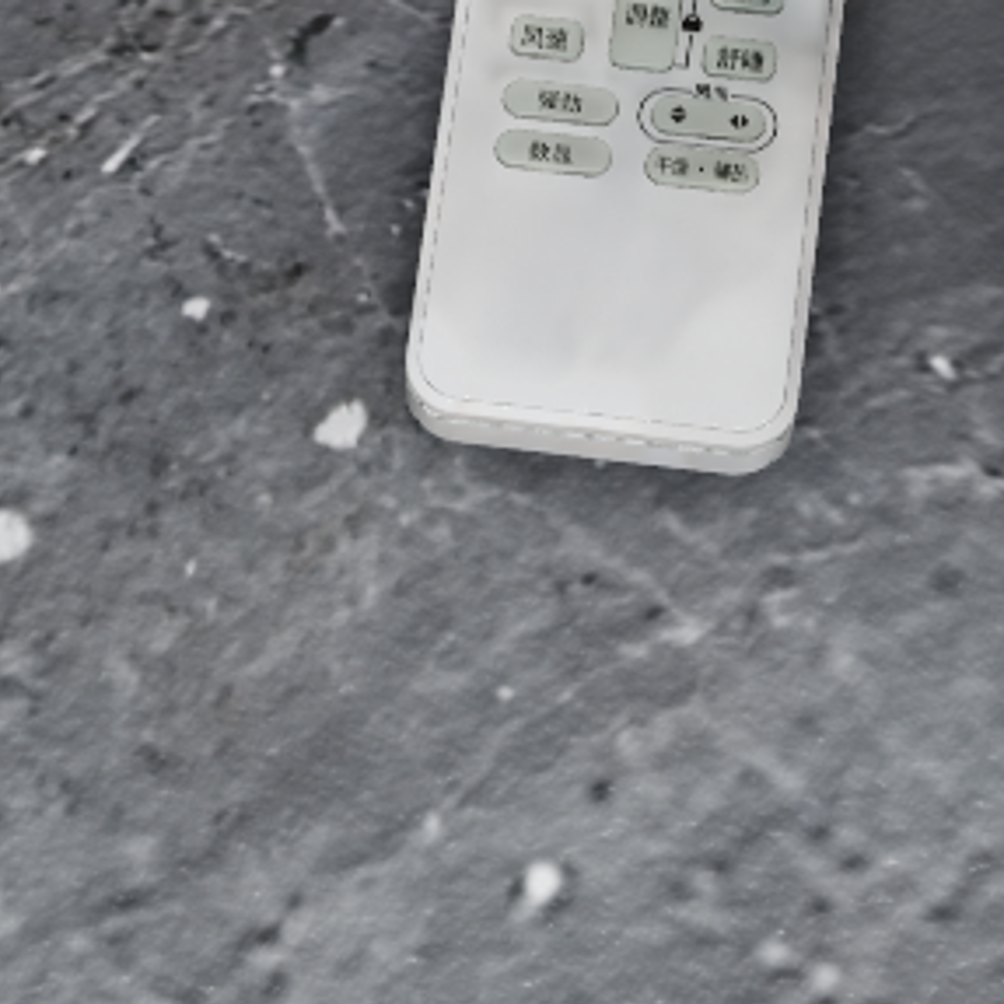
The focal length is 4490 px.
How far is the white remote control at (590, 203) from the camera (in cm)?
62.0
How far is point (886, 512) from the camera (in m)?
0.624
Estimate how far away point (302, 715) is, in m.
0.619
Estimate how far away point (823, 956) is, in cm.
60.5
